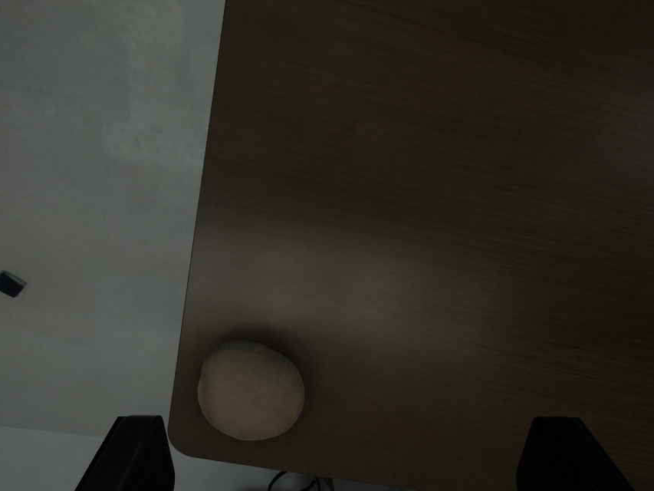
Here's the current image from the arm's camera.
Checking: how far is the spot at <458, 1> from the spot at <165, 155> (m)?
0.805 meters
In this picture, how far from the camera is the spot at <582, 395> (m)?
0.225 meters
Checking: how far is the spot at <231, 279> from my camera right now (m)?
0.200 meters
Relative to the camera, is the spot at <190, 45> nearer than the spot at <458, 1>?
no
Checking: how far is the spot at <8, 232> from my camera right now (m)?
0.862 meters
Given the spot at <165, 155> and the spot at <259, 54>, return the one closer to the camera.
the spot at <259, 54>
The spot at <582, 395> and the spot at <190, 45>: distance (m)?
0.902 meters
